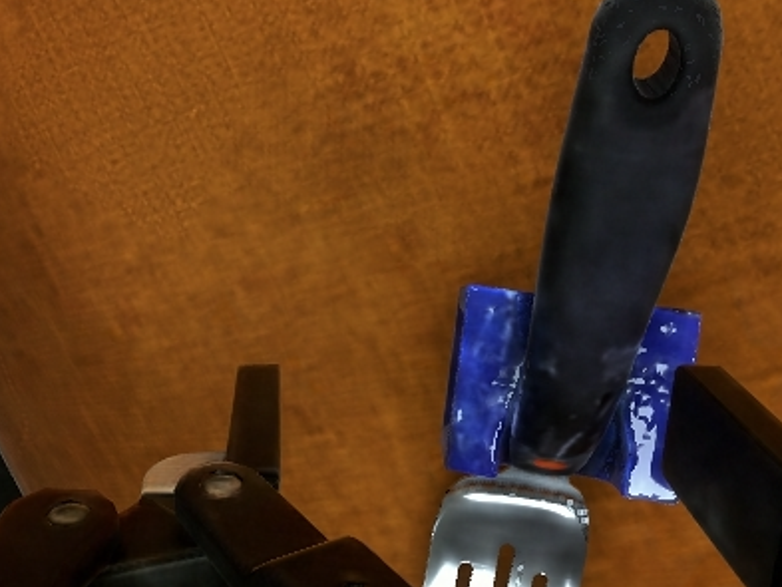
<question>How far left/right, up/down and in/out from the fingertips is pixel column 601, row 140?</question>
<answer>right: 2.5cm, then up: 4.4cm, then forward: 1.8cm</answer>
<question>Does the spatula seen at column 554, row 379 appear on the left or right relative to the tool tip?</question>
<answer>right</answer>
<question>What's the range from the camera to pixel column 470, row 367?</question>
<answer>20.6cm</answer>
<question>Along the tool's pointing axis, how far past the tip is the spatula seen at column 554, row 379?</question>
<answer>2.7cm</answer>
